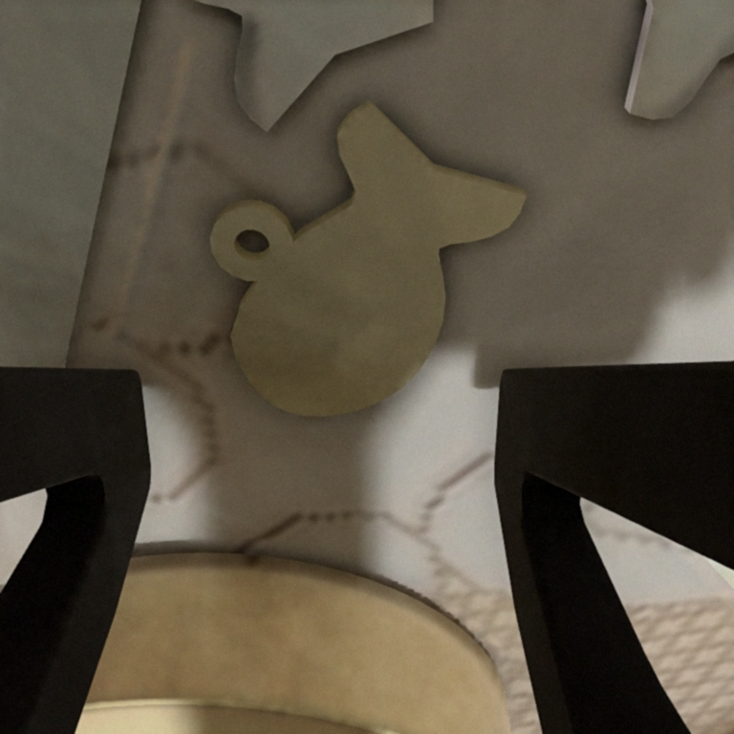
Query: The pale yellow fish-shaped tag at column 338, row 334 and the spot at column 666, row 510: which one is nearer to the camera?
Result: The spot at column 666, row 510
Query: Give the depth of the spot at column 237, row 715 relative to the camera.
Result: 10.2cm
Query: Please report the distance between the lens and the spot at column 552, row 515.
Result: 7.2cm
Query: Check the photo: how much farther is the spot at column 284, row 689 than the spot at column 99, row 155?
Result: 2.6cm
Query: Depth comparison between the spot at column 356, row 710 and the spot at column 537, row 632: which is farther?
Result: The spot at column 356, row 710
Query: Please compute the straight-line distance between the pale yellow fish-shaped tag at column 338, row 334 and the spot at column 552, row 515.
Result: 3.4cm
